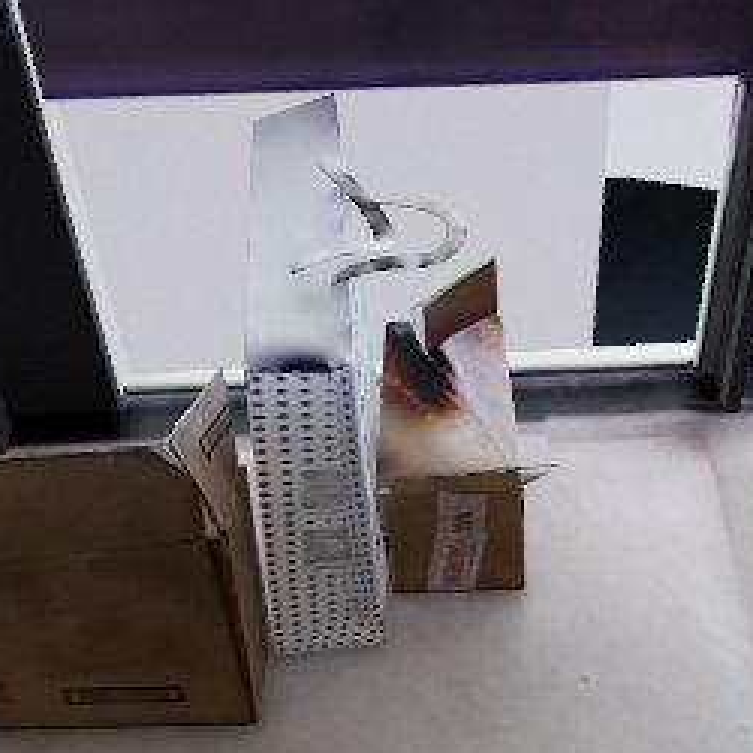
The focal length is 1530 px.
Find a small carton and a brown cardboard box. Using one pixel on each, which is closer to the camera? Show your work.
Small carton: pixel (438, 522), depth ≈ 142.3 cm
Brown cardboard box: pixel (55, 637), depth ≈ 126.8 cm
Comparison: 126.8 < 142.3
Closer: brown cardboard box
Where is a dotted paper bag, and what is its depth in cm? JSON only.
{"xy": [338, 582], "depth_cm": 137.8}
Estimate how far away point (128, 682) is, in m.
1.335
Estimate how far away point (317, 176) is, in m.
1.287
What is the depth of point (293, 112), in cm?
133.7
